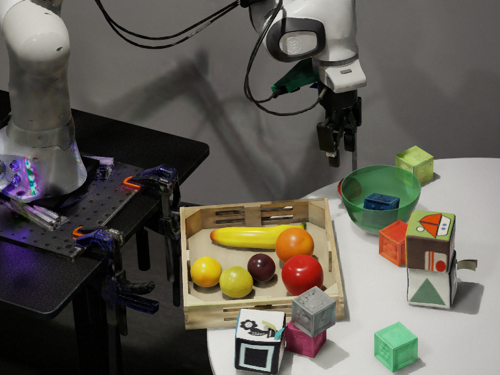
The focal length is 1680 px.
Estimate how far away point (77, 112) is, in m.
3.494
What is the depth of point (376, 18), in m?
4.033
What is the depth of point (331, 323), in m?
2.885
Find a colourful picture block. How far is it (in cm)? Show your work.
Position in the image: (436, 234)
Edge pixels: (426, 270), (433, 211)
Size in the image = √((433 − 426)² + (270 − 211)²) = 59 px
Physical size ≈ 10.4 cm
Depth = focal length × physical size ÷ size in the image = 1680 × 10.4 ÷ 59 = 296.1 cm
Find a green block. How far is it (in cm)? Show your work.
Position in the image: (401, 353)
Edge pixels: (386, 326), (405, 367)
Size in the image = √((405 − 386)² + (367 − 326)²) = 45 px
Physical size ≈ 7.5 cm
Depth = focal length × physical size ÷ size in the image = 1680 × 7.5 ÷ 45 = 280.0 cm
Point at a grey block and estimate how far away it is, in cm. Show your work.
Position in the image: (305, 314)
Edge pixels: (302, 293), (324, 330)
Size in the image = √((324 − 302)² + (330 − 293)²) = 43 px
Physical size ≈ 7.3 cm
Depth = focal length × physical size ÷ size in the image = 1680 × 7.3 ÷ 43 = 285.2 cm
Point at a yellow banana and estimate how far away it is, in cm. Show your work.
Position in the image: (245, 234)
Edge pixels: (257, 227), (259, 247)
Size in the image = √((259 − 257)² + (247 − 227)²) = 20 px
Physical size ≈ 3.9 cm
Depth = focal length × physical size ÷ size in the image = 1680 × 3.9 ÷ 20 = 327.6 cm
